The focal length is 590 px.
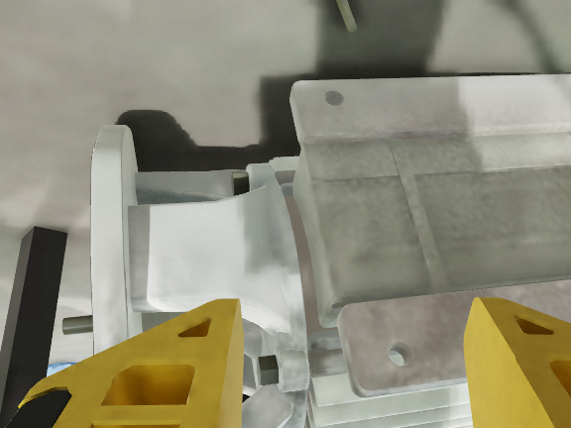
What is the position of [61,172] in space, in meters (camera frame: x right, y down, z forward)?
(-0.138, -0.025, 0.367)

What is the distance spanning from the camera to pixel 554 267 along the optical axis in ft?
0.830

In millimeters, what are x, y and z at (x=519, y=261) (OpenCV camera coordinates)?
(102, 20, 252)

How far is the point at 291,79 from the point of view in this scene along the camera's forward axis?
0.302 m

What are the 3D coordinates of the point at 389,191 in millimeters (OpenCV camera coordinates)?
(47, -10, 262)

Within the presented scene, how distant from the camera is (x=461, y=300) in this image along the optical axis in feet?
0.755

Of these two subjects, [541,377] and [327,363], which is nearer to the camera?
[541,377]

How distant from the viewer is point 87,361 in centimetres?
8.3

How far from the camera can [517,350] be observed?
0.084 metres

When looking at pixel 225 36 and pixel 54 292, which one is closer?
pixel 225 36

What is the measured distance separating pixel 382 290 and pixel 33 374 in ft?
0.878

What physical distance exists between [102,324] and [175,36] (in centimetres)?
13.5

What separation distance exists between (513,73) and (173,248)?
200 millimetres

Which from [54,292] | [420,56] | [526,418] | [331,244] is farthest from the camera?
[54,292]

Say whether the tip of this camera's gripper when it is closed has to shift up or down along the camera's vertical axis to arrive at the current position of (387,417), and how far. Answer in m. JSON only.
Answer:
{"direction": "down", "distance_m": 0.078}

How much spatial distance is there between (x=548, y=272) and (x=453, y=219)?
4.6 centimetres

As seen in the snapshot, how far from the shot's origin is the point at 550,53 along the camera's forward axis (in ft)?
0.972

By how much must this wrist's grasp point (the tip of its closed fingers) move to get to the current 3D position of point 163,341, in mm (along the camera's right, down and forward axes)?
(-31, 1, -18)

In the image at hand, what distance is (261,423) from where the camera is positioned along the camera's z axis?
0.264 meters

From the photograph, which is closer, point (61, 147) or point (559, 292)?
point (559, 292)

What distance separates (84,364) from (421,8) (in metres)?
0.232

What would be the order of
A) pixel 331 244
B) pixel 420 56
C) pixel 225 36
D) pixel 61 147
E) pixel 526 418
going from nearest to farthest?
pixel 526 418 → pixel 331 244 → pixel 225 36 → pixel 420 56 → pixel 61 147

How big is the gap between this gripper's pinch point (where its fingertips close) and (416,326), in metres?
0.124

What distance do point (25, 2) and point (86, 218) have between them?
0.202 metres

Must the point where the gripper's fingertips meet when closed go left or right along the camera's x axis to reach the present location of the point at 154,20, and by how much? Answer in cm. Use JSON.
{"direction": "left", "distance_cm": 7.1}

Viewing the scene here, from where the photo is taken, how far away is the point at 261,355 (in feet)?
0.989

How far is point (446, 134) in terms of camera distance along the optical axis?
27.8 centimetres
